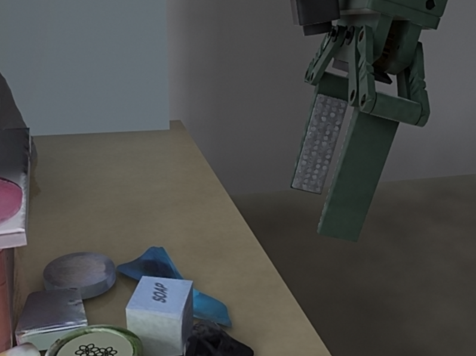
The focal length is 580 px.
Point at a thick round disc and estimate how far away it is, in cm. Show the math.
Position in the image: (95, 277)
Endpoints: (43, 275), (115, 275)
Span in pixels = 115 - 43 = 72 px
True span ~ 8.0 cm
Depth = focal length * true span / span in pixels = 580 * 8.0 / 72 = 64.4 cm
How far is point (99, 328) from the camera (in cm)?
55.1
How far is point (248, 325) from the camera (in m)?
0.635
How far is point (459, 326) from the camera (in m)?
1.504
